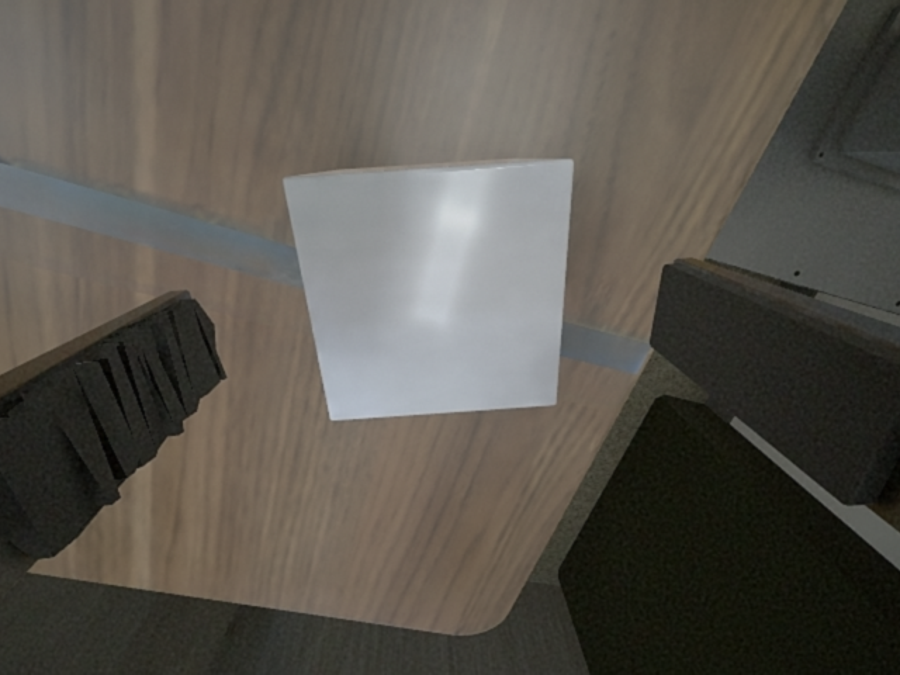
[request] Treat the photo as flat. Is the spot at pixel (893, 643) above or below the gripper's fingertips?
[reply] The spot at pixel (893, 643) appears below the gripper's fingertips in the photo.
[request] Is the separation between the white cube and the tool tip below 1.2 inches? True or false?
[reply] True
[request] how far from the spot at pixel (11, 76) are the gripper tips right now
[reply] Around 6.7 inches to the spot at pixel (11, 76).
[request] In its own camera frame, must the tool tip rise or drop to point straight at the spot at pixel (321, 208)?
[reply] Camera frame says up.
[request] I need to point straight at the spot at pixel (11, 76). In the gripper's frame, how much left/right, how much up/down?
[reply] Move the gripper 5.4 inches to the left and 2.2 inches up.
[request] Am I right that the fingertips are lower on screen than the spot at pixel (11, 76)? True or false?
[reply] True.
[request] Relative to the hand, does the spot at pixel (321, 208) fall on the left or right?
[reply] Looks like left.
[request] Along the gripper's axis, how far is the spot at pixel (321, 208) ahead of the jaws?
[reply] Estimated 0.6 inches.
